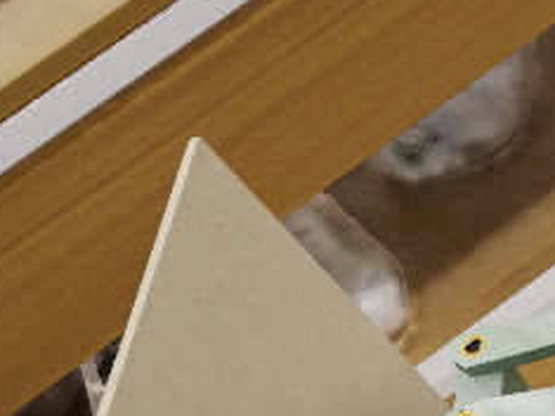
(1) Depth reading at the surface at column 190, row 395 in centimetres? Just the number.
Solution: 28.7
(2) Work out how far the surface at column 263, row 414 is from the camera's viewpoint. Use centimetres. Just the number.
Solution: 30.6
(3) Is the surface at column 218, row 287 less than 20 cm from the camera? Write 1 for yes and 0 for no.
Solution: 0
(4) The surface at column 234, row 358 and the surface at column 320, row 209: which is further from the camera?
Solution: surface at column 320, row 209
(5) camera-to-surface at column 294, row 381 minus camera-to-surface at column 546, row 329 in centimetres? Just the number.
Solution: 4.5
